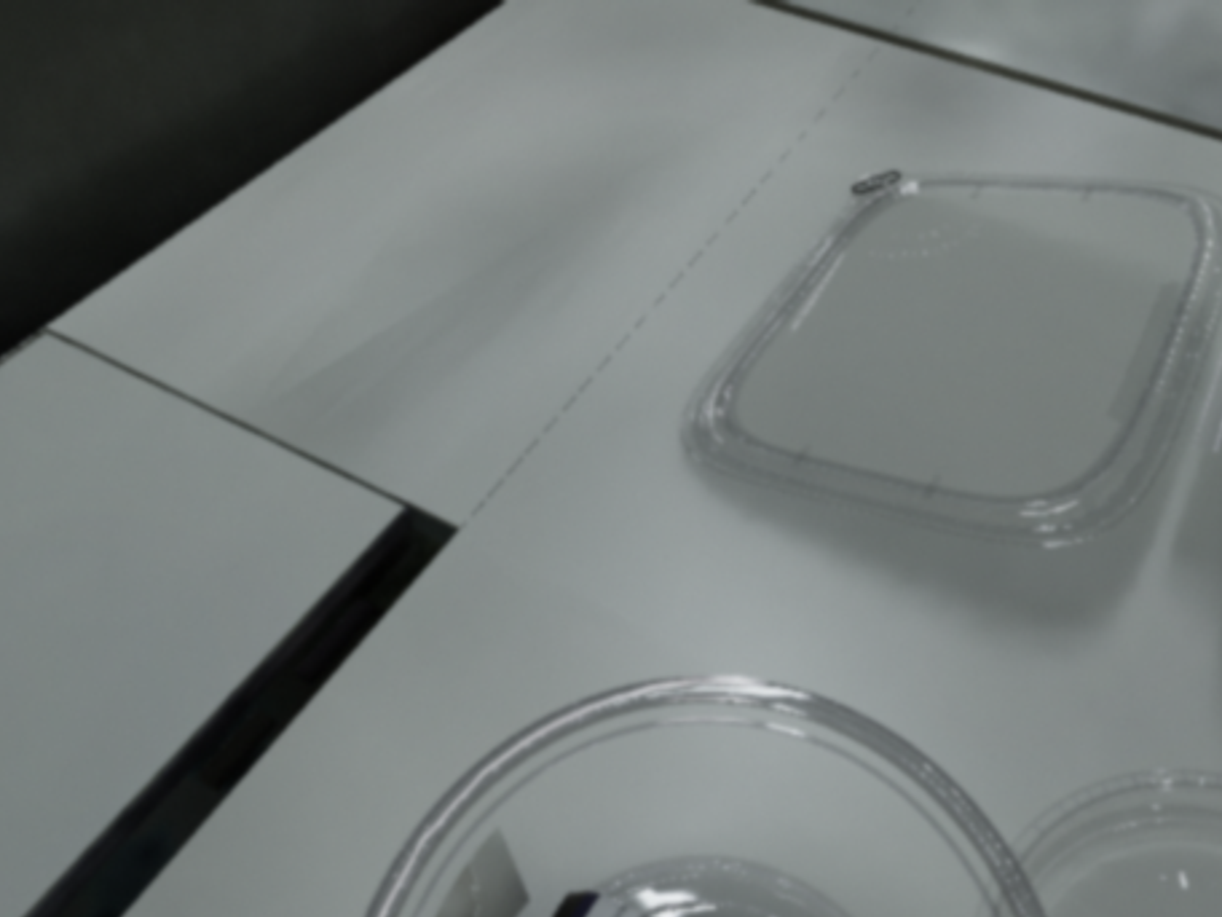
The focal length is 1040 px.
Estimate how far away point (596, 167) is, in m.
0.42
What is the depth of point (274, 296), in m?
0.37
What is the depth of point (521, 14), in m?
0.50
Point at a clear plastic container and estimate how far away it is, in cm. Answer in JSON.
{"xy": [877, 357], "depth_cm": 33.5}
